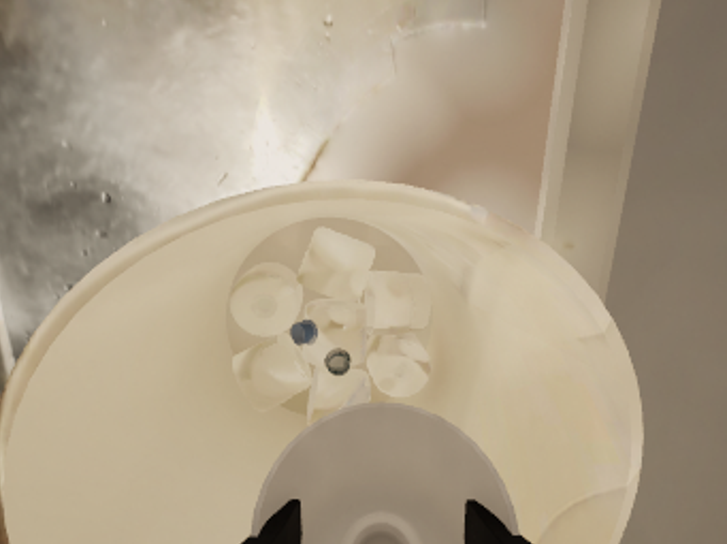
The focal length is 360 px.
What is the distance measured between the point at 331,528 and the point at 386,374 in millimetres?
212

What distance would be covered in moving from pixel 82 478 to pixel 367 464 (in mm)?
120

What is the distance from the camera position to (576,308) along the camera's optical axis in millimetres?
129

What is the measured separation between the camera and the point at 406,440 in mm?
110

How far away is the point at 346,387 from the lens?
0.326m

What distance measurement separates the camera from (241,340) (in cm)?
35.9

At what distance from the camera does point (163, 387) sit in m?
0.217

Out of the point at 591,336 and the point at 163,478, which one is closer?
the point at 591,336

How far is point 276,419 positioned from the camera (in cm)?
34.7

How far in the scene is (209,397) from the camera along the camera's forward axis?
0.281 meters

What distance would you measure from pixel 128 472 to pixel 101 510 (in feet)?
0.076

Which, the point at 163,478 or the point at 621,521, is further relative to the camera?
the point at 163,478

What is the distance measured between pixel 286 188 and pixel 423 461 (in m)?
0.094

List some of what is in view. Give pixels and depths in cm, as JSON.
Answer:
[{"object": "white short cylinder", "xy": [367, 468], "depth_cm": 12.0}]

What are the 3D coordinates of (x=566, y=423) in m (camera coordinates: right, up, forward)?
(0.103, -0.076, 0.172)

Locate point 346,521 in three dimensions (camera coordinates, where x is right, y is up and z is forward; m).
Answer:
(-0.006, -0.088, 0.119)

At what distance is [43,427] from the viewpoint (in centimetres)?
12.0

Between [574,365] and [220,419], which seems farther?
[220,419]
